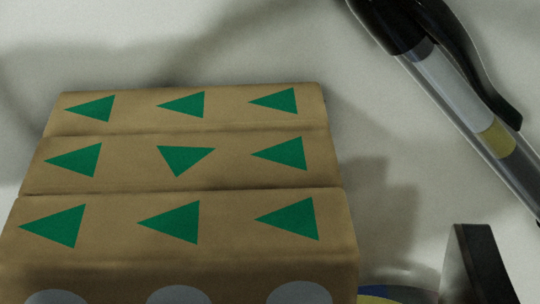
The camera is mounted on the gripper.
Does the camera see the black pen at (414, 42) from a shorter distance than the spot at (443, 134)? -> yes
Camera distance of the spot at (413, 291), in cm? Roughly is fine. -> 18 cm
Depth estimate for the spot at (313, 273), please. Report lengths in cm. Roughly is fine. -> 11 cm
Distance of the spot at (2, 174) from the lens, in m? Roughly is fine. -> 0.16 m
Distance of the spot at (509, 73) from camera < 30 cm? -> yes
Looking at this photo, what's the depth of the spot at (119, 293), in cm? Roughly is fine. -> 11 cm
